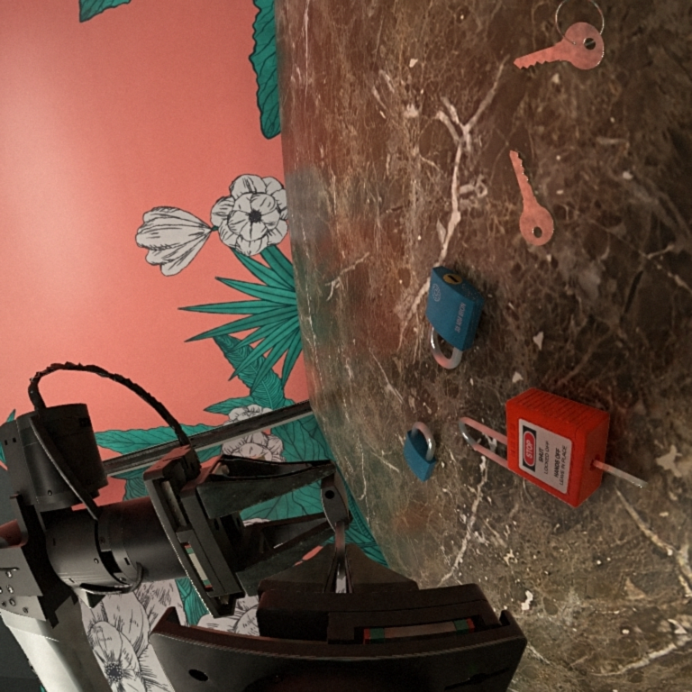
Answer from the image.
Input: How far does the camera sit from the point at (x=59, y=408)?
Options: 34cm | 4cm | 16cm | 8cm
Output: 16cm
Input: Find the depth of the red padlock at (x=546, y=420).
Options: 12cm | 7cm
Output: 12cm
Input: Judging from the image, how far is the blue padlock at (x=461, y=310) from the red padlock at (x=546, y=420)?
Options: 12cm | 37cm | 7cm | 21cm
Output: 7cm
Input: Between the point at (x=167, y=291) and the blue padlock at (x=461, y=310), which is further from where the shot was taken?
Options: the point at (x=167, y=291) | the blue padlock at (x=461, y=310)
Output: the point at (x=167, y=291)
